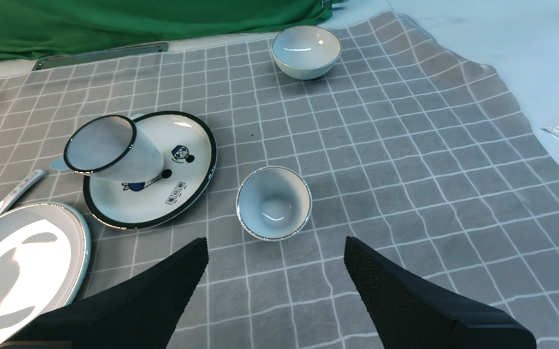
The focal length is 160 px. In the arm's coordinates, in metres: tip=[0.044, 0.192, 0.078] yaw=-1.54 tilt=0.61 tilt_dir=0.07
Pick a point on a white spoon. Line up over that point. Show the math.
White spoon: pixel (14, 193)
Where the gripper would land: (280, 244)
Offset right in the image ≈ -0.393 m
Offset up in the image ≈ 0.071 m
Image right, in the arm's axes = (cos(yaw), sin(yaw)) = (cos(-1.54), sin(-1.54)) = (0.031, -1.000)
Image up, in the arm's axes = (-sin(yaw), cos(yaw)) = (1.000, 0.031)
Move = offset right × image right + offset up × image up = -0.393 × (0.031, -1.000) + 0.071 × (1.000, 0.031) = (0.059, 0.395) m
Goal = tip + move = (0.044, 0.192) + (0.059, 0.395) = (0.103, 0.587) m
Length of the move = √(0.059² + 0.395²) = 0.399 m
Already lined up (within 0.02 m)? 0.399 ≥ 0.02, so no
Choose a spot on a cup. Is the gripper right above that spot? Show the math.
Cup: pixel (271, 192)
Where the gripper would land: (280, 244)
Offset right in the image ≈ -0.011 m
Offset up in the image ≈ 0.065 m
Image right, in the arm's axes = (cos(yaw), sin(yaw)) = (cos(-1.54), sin(-1.54)) = (0.031, -1.000)
Image up, in the arm's axes = (-sin(yaw), cos(yaw)) = (1.000, 0.031)
Move = offset right × image right + offset up × image up = -0.011 × (0.031, -1.000) + 0.065 × (1.000, 0.031) = (0.065, 0.013) m
Goal = tip + move = (0.044, 0.192) + (0.065, 0.013) = (0.109, 0.205) m
Length of the move = √(0.065² + 0.013²) = 0.066 m
Lined up (within 0.02 m)? 0.066 ≥ 0.02, so no
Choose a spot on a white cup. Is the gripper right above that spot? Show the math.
White cup: pixel (105, 136)
Where the gripper would land: (280, 244)
Offset right in the image ≈ -0.220 m
Offset up in the image ≈ 0.130 m
Image right, in the arm's axes = (cos(yaw), sin(yaw)) = (cos(-1.54), sin(-1.54)) = (0.031, -1.000)
Image up, in the arm's axes = (-sin(yaw), cos(yaw)) = (1.000, 0.031)
Move = offset right × image right + offset up × image up = -0.220 × (0.031, -1.000) + 0.130 × (1.000, 0.031) = (0.123, 0.224) m
Goal = tip + move = (0.044, 0.192) + (0.123, 0.224) = (0.167, 0.416) m
Length of the move = √(0.123² + 0.224²) = 0.256 m
Lined up (within 0.02 m)? 0.256 ≥ 0.02, so no
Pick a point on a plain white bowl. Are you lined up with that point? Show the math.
Plain white bowl: pixel (310, 48)
Where the gripper would land: (280, 244)
Offset right in the image ≈ 0.066 m
Offset up in the image ≈ 0.372 m
Image right, in the arm's axes = (cos(yaw), sin(yaw)) = (cos(-1.54), sin(-1.54)) = (0.031, -1.000)
Image up, in the arm's axes = (-sin(yaw), cos(yaw)) = (1.000, 0.031)
Move = offset right × image right + offset up × image up = 0.066 × (0.031, -1.000) + 0.372 × (1.000, 0.031) = (0.374, -0.054) m
Goal = tip + move = (0.044, 0.192) + (0.374, -0.054) = (0.418, 0.138) m
Length of the move = √(0.374² + (-0.054)²) = 0.378 m
Lined up (within 0.02 m)? 0.378 ≥ 0.02, so no
